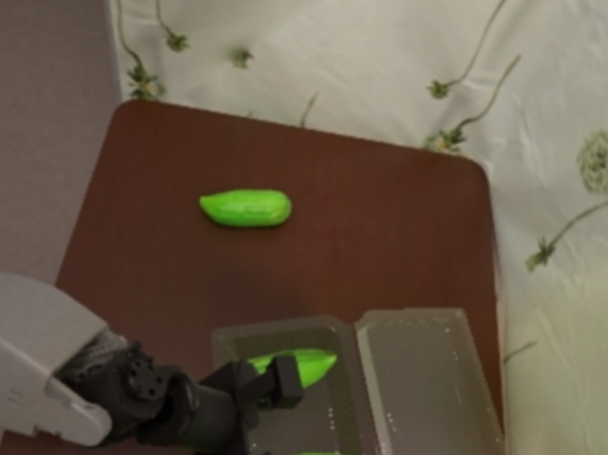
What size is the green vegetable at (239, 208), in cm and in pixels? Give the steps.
Real span ≈ 12.2 cm
Opposite edges: (202, 208), (290, 208)
Span in pixels = 290 − 202 = 88 px
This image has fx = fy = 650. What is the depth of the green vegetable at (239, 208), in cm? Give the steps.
Distance = focal length × real span / span in pixels = 650 × 12.2 / 88 = 90.1 cm
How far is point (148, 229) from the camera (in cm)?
89.2
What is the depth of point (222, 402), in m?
0.62
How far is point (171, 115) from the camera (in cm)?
100.2
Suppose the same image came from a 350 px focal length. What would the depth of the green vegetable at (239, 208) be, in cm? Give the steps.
Distance = focal length × real span / span in pixels = 350 × 12.2 / 88 = 48.5 cm
